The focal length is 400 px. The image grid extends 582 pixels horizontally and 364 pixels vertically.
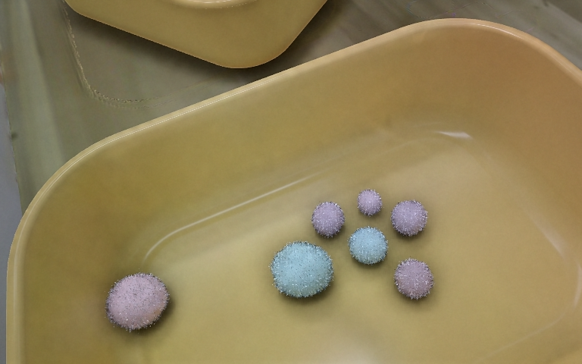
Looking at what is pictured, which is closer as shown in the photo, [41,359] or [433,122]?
[41,359]

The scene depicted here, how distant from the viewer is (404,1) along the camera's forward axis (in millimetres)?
314

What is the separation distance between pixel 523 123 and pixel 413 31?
0.241ft

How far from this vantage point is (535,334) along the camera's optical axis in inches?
6.99

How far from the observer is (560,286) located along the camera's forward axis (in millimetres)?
187

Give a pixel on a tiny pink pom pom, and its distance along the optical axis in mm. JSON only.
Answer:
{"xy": [364, 201], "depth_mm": 211}

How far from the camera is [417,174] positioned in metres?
0.23

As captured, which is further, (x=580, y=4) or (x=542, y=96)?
(x=580, y=4)

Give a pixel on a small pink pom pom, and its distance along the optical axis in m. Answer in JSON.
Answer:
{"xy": [406, 214], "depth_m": 0.198}

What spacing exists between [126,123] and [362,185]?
169 mm

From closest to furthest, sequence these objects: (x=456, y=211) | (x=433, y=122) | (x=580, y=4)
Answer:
(x=456, y=211)
(x=433, y=122)
(x=580, y=4)

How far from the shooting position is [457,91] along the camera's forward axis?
0.23 m

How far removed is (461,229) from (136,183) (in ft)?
0.55

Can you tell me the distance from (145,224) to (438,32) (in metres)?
0.18

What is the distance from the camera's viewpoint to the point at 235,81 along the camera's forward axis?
0.943ft

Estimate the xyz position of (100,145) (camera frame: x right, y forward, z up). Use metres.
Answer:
(-0.086, 0.179, 0.016)

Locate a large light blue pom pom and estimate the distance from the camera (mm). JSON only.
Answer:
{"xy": [314, 272], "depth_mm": 181}

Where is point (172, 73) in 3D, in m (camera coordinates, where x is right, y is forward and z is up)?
(-0.089, 0.299, 0.081)

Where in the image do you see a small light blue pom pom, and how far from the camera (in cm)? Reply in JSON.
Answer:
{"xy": [367, 239], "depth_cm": 19.2}

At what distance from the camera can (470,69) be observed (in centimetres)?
21.2

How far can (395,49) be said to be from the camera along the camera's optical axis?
202 mm
